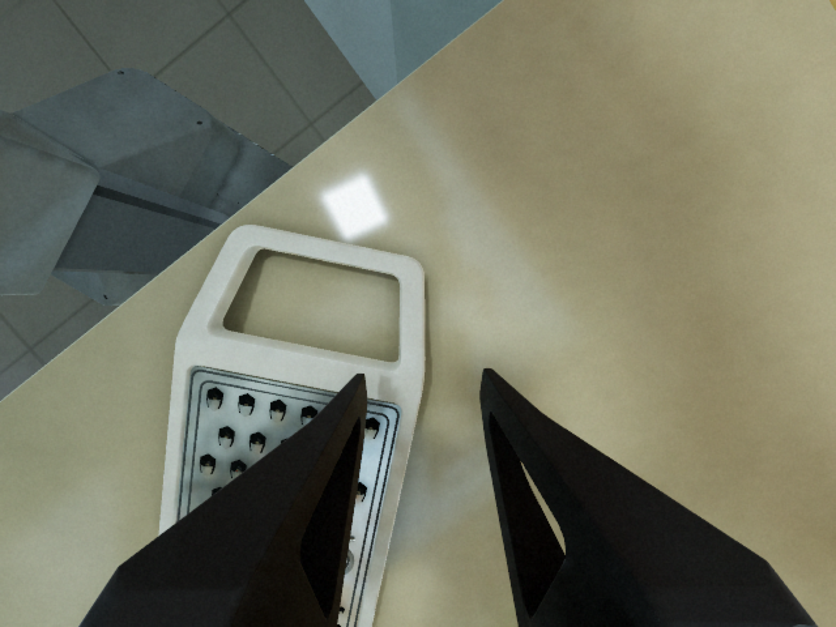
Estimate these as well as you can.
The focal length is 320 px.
What direction, left or right, puts the gripper in line with point (385, 433)?
a) right
b) left
Answer:
b) left
How far off are the gripper fingertips from point (241, 431)?
a) 5.1 cm
b) 9.4 cm
Answer:
b) 9.4 cm
Which side would I find point (267, 426) on relative to my fingers, left or right?
a) right
b) left
Answer:
b) left
Forward distance along the gripper's pointing direction, fingertips to point (385, 433)? I need it in centimeters.
Answer:
1.1 cm.
Ignoring left-right and up-down, how far ahead of the fingers along the tool axis is point (267, 426)? I need it in centimeters.
Answer:
1.3 cm.
